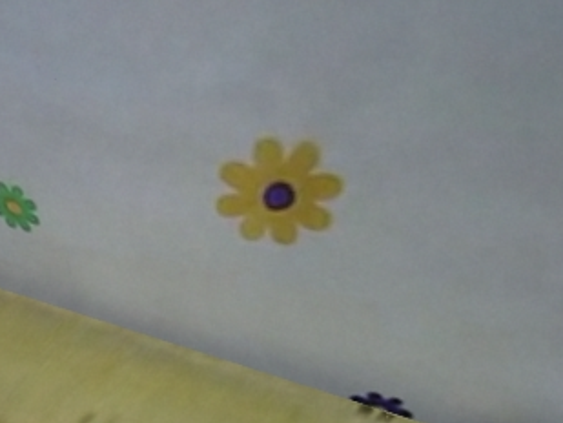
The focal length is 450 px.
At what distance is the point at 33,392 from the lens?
0.16 meters

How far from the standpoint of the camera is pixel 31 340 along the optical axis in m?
0.18

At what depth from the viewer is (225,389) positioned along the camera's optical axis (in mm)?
190

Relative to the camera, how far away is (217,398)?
0.18 m

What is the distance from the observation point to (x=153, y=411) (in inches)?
6.75

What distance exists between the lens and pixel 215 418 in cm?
17.7

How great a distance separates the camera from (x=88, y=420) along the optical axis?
0.523 feet

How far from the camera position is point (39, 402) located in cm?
15.9

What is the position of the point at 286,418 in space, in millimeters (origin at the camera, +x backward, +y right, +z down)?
(-187, 1, 90)

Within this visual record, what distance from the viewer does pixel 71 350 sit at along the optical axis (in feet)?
0.61
